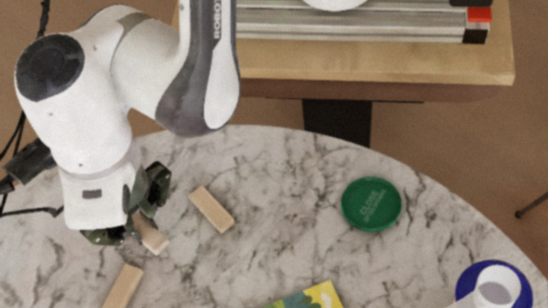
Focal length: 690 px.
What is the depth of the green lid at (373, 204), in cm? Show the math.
Physical size: about 8.6 cm
Edge pixels: (341, 204), (401, 204)
Size in pixels = 401 - 341 = 60 px
Distance = focal length * physical size / size in pixels = 690 * 8.6 / 60 = 98.9 cm
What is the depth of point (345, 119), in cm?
132.4
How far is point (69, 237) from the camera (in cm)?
99.6
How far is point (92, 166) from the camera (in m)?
0.722
